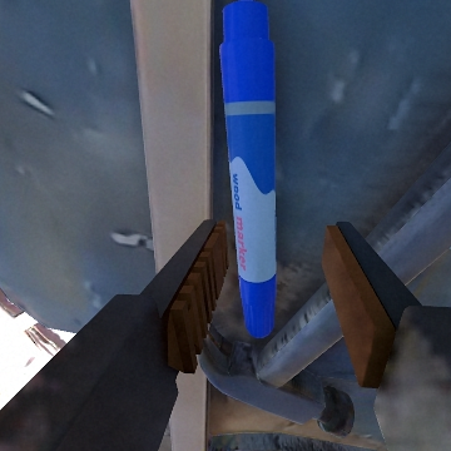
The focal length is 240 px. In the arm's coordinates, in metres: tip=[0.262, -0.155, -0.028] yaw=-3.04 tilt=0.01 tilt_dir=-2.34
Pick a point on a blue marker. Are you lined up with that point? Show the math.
Blue marker: pixel (247, 95)
Going straight down, the gripper lands at: (274, 209)
Gap right in the image ≈ -0.011 m
Gap up in the image ≈ 0.042 m
Image right, in the arm's axes = (cos(yaw), sin(yaw)) = (cos(-3.04), sin(-3.04)) = (-0.995, -0.101)
Image up, in the arm's axes = (-sin(yaw), cos(yaw)) = (0.101, -0.995)
Move = gap right × image right + gap up × image up = -0.011 × (-0.995, -0.101) + 0.042 × (0.101, -0.995) = (0.015, -0.041) m
Goal = tip + move = (0.262, -0.155) + (0.015, -0.041) = (0.277, -0.196) m
Length of the move = √(0.015² + (-0.041)²) = 0.044 m
Lined up (within 0.02 m)? 0.044 ≥ 0.02, so no
